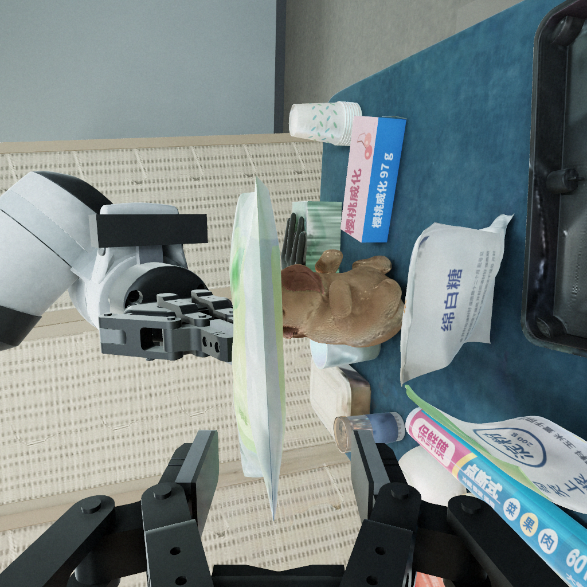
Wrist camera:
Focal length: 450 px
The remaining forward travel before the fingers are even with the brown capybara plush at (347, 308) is 42.6 cm.
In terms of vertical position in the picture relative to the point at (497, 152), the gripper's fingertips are further down.
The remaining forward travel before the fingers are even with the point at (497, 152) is 33.9 cm.
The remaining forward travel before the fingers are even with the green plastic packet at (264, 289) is 1.6 cm.
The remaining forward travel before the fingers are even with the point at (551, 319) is 23.6 cm.
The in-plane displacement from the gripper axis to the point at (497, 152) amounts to 22.0 cm to the right and 15.4 cm up.
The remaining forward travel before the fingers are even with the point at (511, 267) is 30.5 cm.
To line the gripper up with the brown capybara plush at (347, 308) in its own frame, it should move 7.5 cm to the right and 3.5 cm down.
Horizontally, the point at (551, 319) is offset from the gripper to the right.
